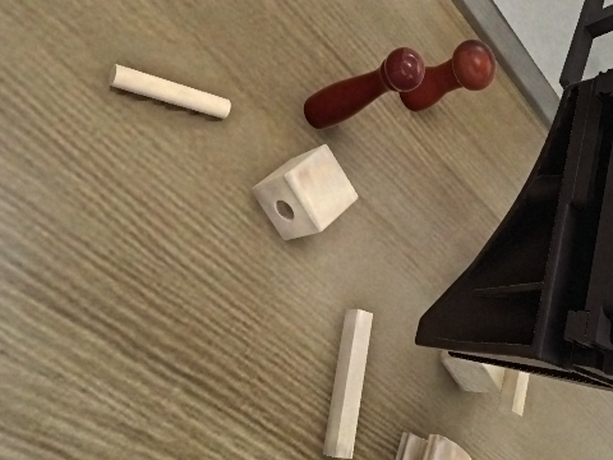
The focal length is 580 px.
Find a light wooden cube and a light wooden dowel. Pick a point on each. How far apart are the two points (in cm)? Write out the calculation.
Light wooden cube: pixel (323, 193), depth ≈ 25.3 cm
Light wooden dowel: pixel (192, 96), depth ≈ 24.1 cm
Offset in the image plane ≈ 6.7 cm
Depth offset = 25.3 - 24.1 = 1.2 cm
Distance = sqrt(offset in the image plane^2 + depth offset^2) = sqrt(6.7^2 + 1.2^2) = 6.8 cm
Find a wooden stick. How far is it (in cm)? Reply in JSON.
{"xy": [515, 382], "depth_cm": 31.3}
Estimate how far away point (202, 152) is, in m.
0.250
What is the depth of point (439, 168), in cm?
35.6
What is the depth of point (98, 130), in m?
0.222
